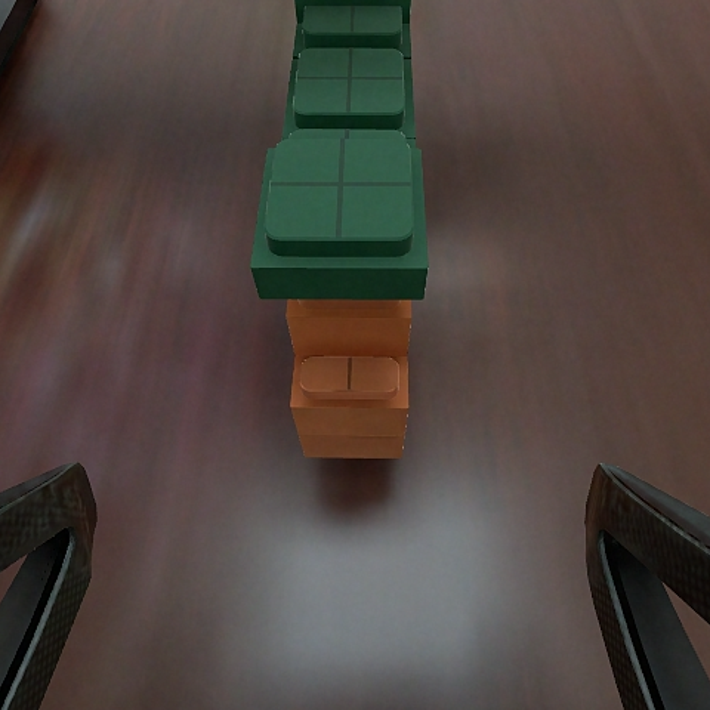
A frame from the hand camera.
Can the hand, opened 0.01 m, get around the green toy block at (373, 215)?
Nope.
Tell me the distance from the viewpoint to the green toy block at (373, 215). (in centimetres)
9.7 cm.
